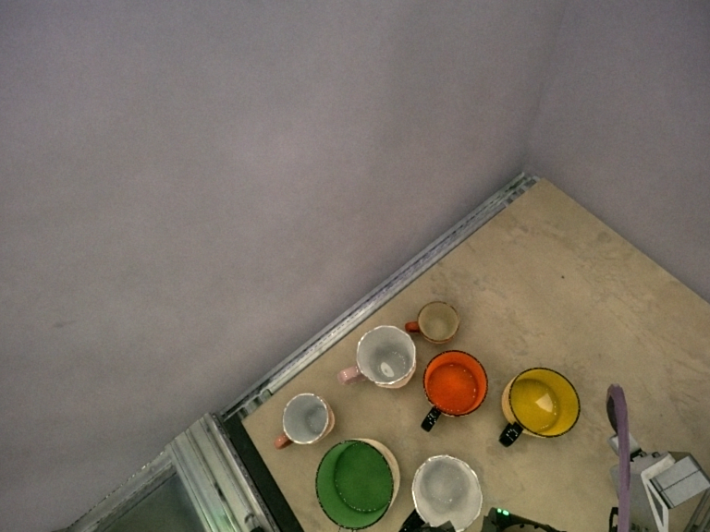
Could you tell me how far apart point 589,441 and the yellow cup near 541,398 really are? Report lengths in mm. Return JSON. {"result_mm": 84}
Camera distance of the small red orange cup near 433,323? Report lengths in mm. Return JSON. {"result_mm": 684}
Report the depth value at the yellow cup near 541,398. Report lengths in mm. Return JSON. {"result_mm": 613}
